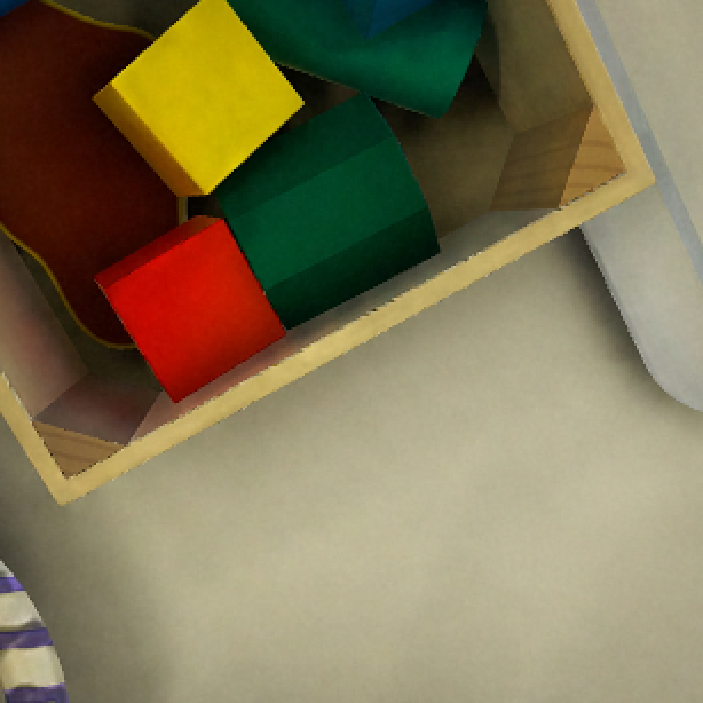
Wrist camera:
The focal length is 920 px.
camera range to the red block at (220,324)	194 millimeters
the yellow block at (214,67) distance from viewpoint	185 millimeters
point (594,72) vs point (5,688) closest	point (594,72)
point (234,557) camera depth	246 millimeters
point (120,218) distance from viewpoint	215 millimeters
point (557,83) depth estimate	187 millimeters
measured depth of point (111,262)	217 millimeters
